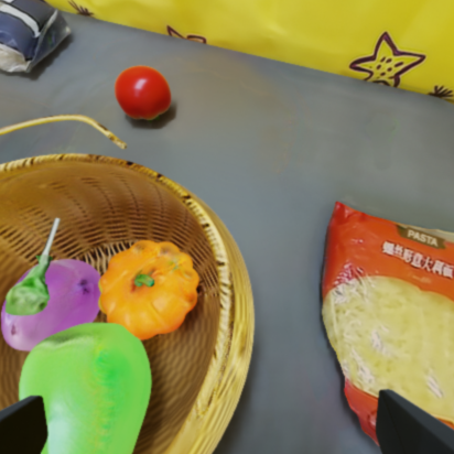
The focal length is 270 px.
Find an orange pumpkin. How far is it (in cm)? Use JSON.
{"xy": [147, 283], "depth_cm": 19.7}
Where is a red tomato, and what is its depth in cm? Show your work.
Pixel: (147, 85)
Endpoints: (114, 94), (170, 94)
Size in pixels = 170 - 114 = 56 px
Real size ≈ 7.0 cm
Depth = focal length · real size / size in pixels = 270 · 7.0 / 56 = 33.8 cm
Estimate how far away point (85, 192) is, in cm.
24.9
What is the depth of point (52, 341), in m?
0.177
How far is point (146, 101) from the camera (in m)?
0.341
